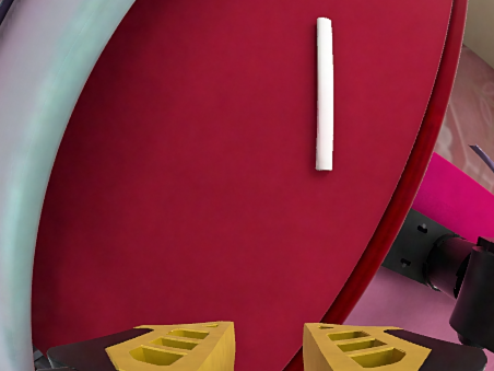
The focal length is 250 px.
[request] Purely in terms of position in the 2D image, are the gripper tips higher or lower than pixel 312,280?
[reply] lower
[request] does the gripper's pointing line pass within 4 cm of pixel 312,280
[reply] yes
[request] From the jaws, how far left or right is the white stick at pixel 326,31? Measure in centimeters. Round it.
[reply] 3 cm right
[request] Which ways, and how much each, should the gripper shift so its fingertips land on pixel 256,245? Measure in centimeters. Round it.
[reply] 1 cm left, 3 cm up, 3 cm forward
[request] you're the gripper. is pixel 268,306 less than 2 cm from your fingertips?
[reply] no
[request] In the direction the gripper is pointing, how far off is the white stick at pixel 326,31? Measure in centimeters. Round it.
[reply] 3 cm
